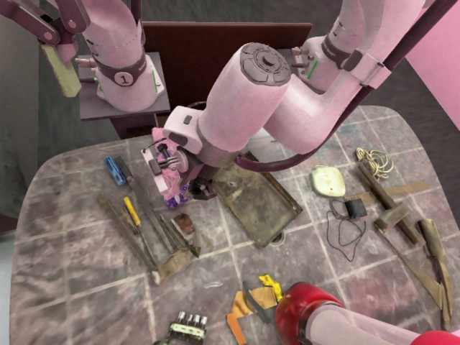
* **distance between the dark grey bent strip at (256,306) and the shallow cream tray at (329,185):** 0.38 m
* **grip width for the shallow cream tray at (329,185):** 0.09 m
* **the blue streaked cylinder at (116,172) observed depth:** 0.55 m
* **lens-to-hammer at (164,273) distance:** 0.47 m
